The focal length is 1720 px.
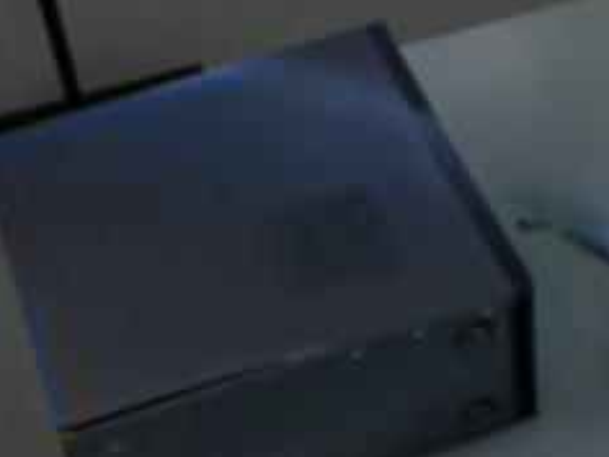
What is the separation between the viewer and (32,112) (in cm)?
289.9

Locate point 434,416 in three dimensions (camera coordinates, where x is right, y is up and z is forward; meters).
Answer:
(0.104, -0.150, 1.367)

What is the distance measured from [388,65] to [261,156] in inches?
5.91

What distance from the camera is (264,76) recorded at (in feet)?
4.95

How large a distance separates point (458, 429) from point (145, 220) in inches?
11.93

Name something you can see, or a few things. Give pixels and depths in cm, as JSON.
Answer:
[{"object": "grey box", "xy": [233, 298], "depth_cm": 132.8}]

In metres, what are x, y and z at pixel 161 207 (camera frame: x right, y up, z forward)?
(-0.115, 0.017, 1.406)

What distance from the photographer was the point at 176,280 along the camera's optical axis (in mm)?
1348

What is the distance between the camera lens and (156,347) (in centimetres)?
130.1

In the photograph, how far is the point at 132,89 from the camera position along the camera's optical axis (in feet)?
9.56

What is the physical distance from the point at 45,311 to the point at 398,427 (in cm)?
28.9

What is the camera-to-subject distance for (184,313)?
1.32 meters

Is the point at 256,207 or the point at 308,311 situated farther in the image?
the point at 256,207

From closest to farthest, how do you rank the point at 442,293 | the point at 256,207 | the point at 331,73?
the point at 442,293 → the point at 256,207 → the point at 331,73

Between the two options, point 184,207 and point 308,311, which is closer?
point 308,311

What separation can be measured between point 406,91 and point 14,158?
0.34m

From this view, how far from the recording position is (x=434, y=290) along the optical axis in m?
1.31

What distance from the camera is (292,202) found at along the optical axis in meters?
1.40
